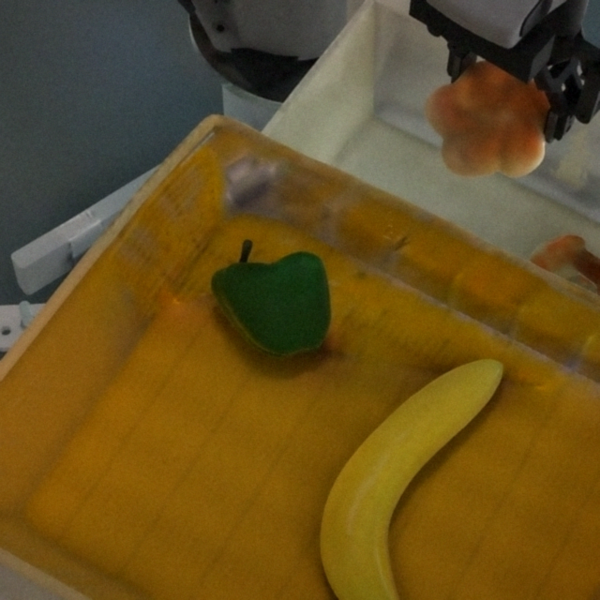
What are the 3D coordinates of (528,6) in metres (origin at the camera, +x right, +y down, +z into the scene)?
(0.136, -0.175, 0.992)

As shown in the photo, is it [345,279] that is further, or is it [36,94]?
[36,94]

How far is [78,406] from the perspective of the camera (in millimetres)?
1049

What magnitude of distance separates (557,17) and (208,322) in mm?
297

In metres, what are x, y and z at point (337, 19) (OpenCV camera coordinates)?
(0.036, -0.268, 1.586)

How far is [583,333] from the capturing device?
1.05 meters

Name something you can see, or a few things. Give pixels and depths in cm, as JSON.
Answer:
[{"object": "green bell pepper", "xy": [297, 315], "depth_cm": 103.4}, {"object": "yellow banana", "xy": [363, 577], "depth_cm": 96.9}]

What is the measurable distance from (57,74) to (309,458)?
160.4 centimetres

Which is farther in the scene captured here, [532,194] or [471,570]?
[532,194]

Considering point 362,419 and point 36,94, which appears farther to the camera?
point 36,94

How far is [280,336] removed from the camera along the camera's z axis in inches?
40.72

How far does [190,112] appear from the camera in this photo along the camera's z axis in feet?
8.21

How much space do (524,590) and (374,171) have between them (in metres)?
0.46

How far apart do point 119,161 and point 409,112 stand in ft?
3.73

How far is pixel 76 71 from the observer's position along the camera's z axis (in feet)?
8.33

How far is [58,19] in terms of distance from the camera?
258.8 centimetres

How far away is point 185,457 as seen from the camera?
40.90 inches

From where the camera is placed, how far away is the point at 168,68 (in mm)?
2543
